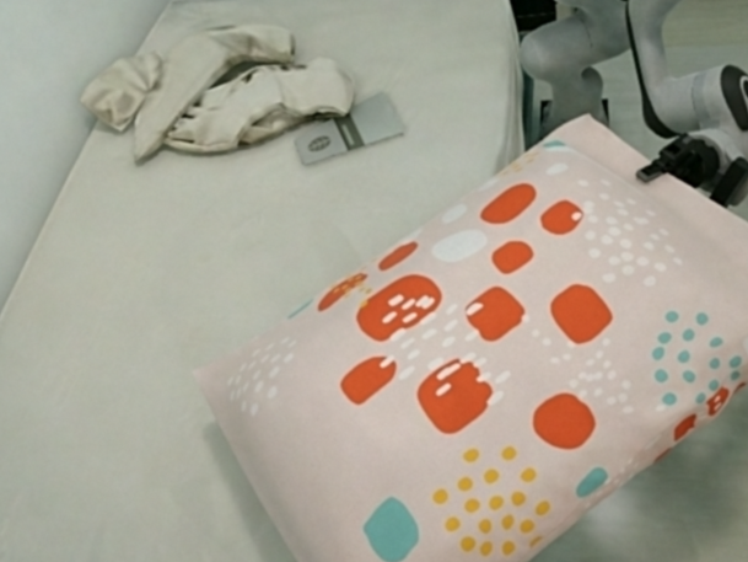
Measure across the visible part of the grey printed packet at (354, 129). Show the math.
Physical span ≈ 20.6 cm
Edges: (299, 158), (392, 111)
Span in pixels = √((392 − 299)² + (158 − 111)²) = 104 px
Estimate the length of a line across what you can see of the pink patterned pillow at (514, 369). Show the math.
Physical span ≈ 67.8 cm
Edges: (276, 527), (741, 219)
Span in pixels = √((741 − 276)² + (527 − 219)²) = 558 px
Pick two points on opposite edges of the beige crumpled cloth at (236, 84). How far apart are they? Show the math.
Physical span ≈ 51.4 cm
Edges: (98, 119), (333, 60)
Span in pixels = √((333 − 98)² + (119 − 60)²) = 242 px
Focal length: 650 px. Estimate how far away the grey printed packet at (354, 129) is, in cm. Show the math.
Distance = focal length × physical span / span in pixels = 650 × 20.6 / 104 = 128.8 cm
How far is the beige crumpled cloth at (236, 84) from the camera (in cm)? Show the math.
Distance = focal length × physical span / span in pixels = 650 × 51.4 / 242 = 138.1 cm
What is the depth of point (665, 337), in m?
0.698
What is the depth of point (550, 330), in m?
0.705
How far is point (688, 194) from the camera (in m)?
0.901
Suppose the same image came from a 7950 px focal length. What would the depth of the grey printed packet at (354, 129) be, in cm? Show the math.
Distance = focal length × physical span / span in pixels = 7950 × 20.6 / 104 = 1574.7 cm
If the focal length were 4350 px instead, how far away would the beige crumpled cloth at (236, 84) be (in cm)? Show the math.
Distance = focal length × physical span / span in pixels = 4350 × 51.4 / 242 = 923.9 cm
